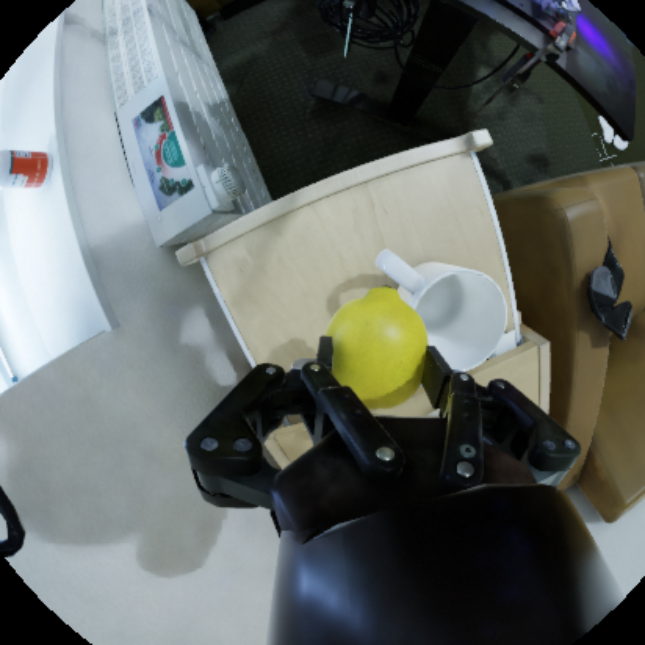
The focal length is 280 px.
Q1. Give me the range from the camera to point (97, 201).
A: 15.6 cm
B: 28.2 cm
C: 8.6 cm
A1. B: 28.2 cm

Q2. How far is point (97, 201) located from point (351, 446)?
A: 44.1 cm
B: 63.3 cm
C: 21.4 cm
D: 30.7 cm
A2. A: 44.1 cm

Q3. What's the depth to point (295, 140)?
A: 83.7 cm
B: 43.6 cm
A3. A: 83.7 cm

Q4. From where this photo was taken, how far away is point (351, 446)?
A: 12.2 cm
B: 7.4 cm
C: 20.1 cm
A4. B: 7.4 cm

